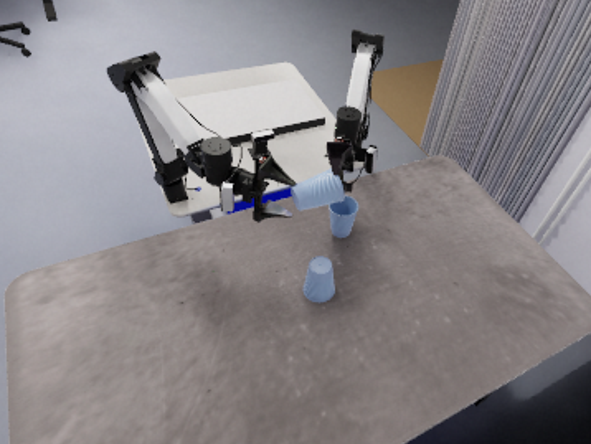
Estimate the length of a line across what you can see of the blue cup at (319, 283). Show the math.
Actual span ≈ 12.1 cm
Opposite edges: (319, 255), (319, 301)
Span in the image = 301 − 255 = 46 px
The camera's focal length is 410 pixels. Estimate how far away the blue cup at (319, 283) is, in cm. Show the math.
Distance = focal length × actual span ÷ span in the image = 410 × 12.1 ÷ 46 = 107.8 cm
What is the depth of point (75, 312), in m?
0.965
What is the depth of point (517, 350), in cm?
101.9
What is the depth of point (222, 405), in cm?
86.5
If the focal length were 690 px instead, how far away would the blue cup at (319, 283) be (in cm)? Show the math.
Distance = focal length × actual span ÷ span in the image = 690 × 12.1 ÷ 46 = 181.5 cm
